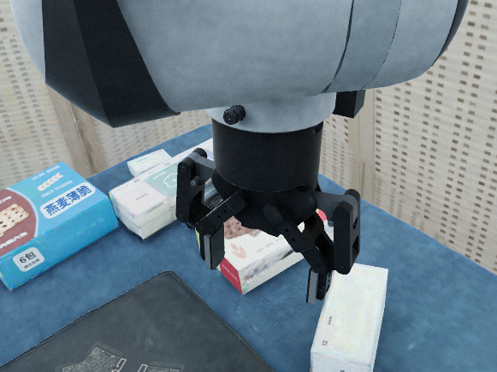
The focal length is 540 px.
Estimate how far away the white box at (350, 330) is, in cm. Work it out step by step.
True size ≈ 6.0 cm
Endpoints: (318, 324), (378, 336)
Size in the image = √((378 - 318)² + (336 - 324)²) = 61 px
Depth = focal length · true size / size in the image = 540 · 6.0 / 61 = 53.1 cm
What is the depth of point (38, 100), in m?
1.068
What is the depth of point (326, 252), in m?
0.407
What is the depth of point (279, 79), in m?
0.205
